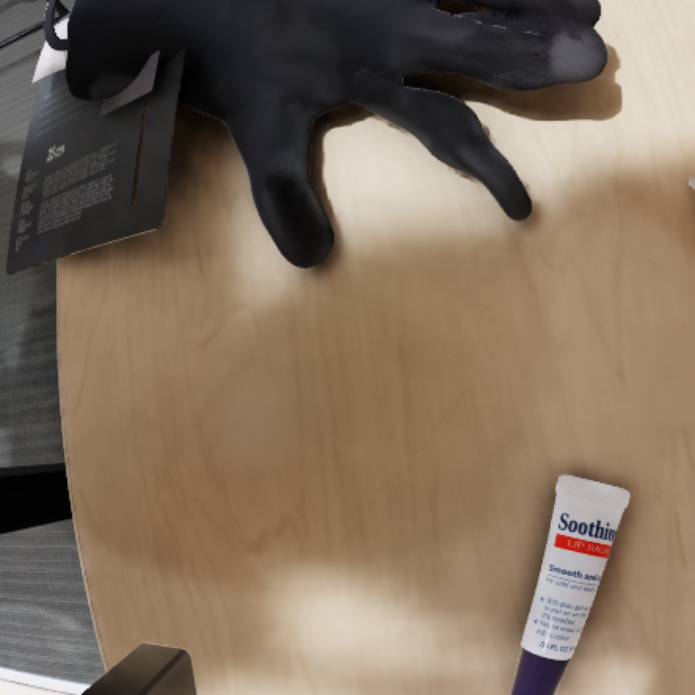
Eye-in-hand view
Query: relative position of the dark flat package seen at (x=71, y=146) wrt fingertips in gripper coords
Result: 177 millimetres to the left / 157 millimetres up / 127 millimetres forward
Query: How far do I need to slide sideways to line up with the white tube seen at (x=584, y=499)?
Result: 44 millimetres to the right
Query: Looking through the gripper camera, what's the vertical distance between the gripper's aim line and the white tube seen at (x=584, y=499)?
Result: 9 millimetres up
Query: What direction, left or right, puts the gripper in line with the black gloves seen at (x=256, y=40)?
Result: left
